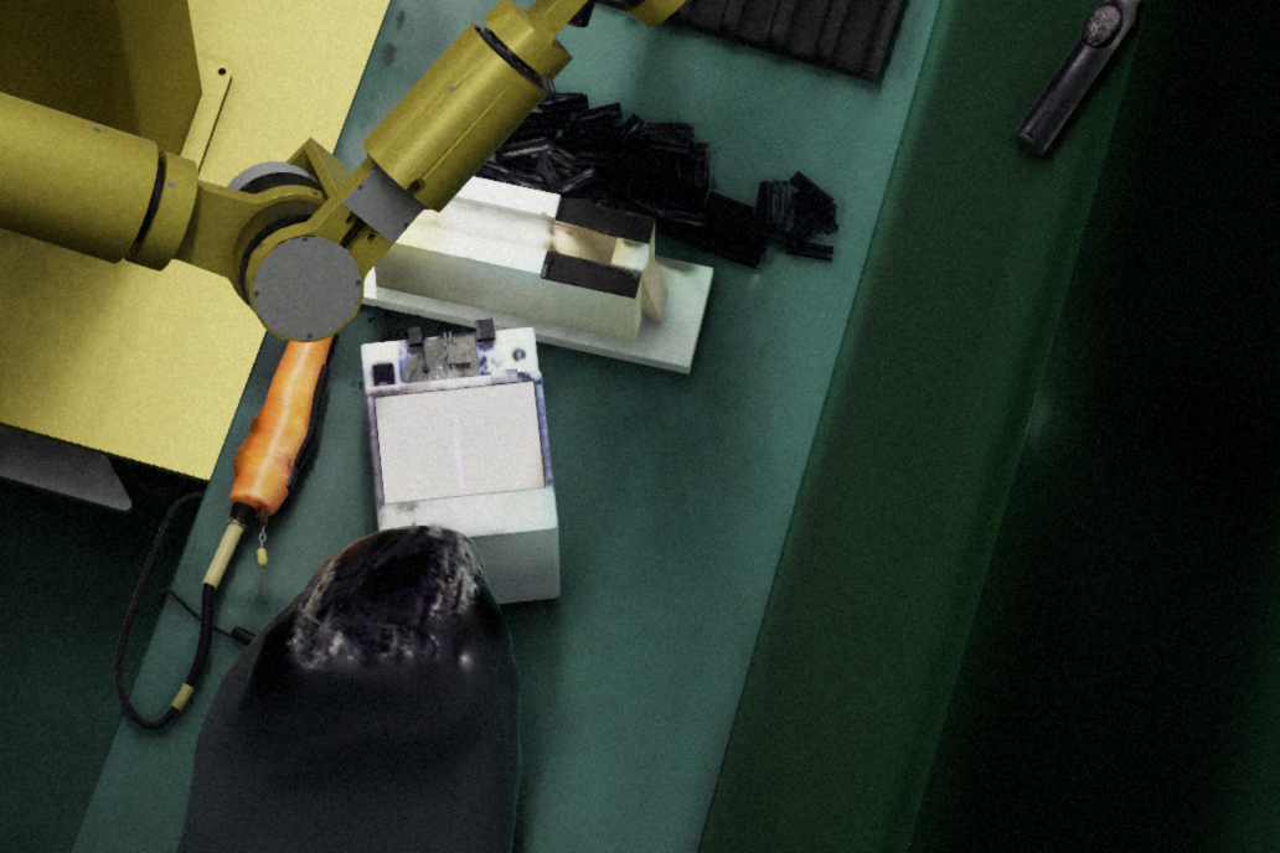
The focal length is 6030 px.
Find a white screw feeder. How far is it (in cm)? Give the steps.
Location: (464, 439)
Edge pixels: (372, 474), (550, 455)
Apparent size = sqrt((550 - 372)**2 + (474 - 455)**2) = 179 px
True size ~ 12.1 cm
Distance = focal length * true size / apparent size = 6030 * 12.1 / 179 = 407.6 cm
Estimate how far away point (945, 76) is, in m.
4.381
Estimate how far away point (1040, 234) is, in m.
4.332
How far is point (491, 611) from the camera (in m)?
4.022
